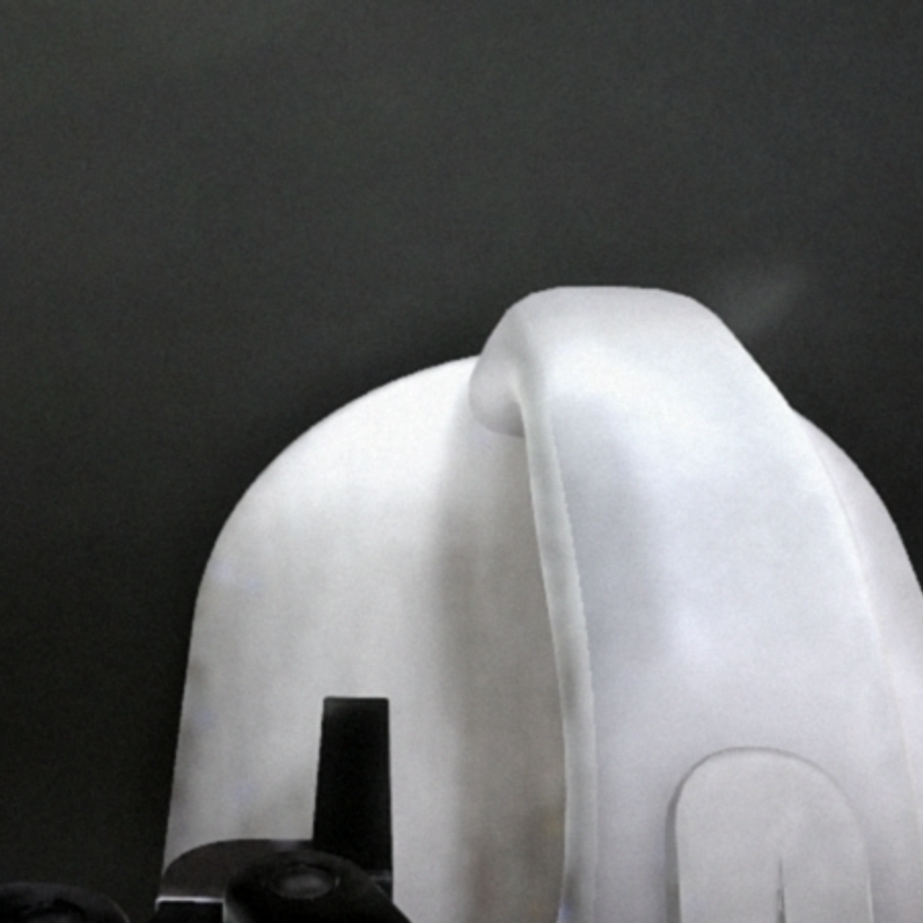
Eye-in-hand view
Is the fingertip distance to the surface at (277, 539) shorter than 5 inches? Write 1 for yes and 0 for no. 1
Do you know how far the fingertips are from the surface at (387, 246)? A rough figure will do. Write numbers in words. Four inches.
